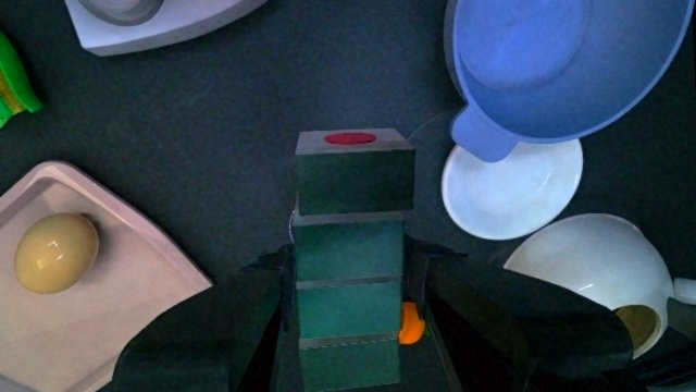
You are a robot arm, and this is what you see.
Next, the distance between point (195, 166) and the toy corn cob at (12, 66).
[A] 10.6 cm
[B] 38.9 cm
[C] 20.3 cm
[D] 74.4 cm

A

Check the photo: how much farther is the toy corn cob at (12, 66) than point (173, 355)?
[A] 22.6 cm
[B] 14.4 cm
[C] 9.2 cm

B

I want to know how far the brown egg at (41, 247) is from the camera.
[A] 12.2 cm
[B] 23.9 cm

B

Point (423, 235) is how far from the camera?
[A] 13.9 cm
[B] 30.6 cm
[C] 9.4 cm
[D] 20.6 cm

B

